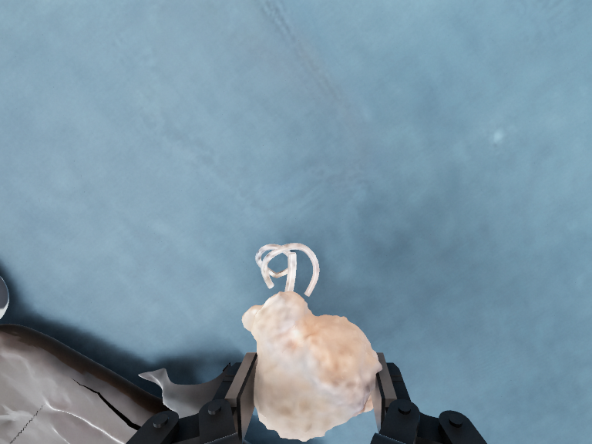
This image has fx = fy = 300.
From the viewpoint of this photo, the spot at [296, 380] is 135 millimetres away.
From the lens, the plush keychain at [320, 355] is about 134 millimetres away.
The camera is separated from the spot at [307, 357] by 134 millimetres.
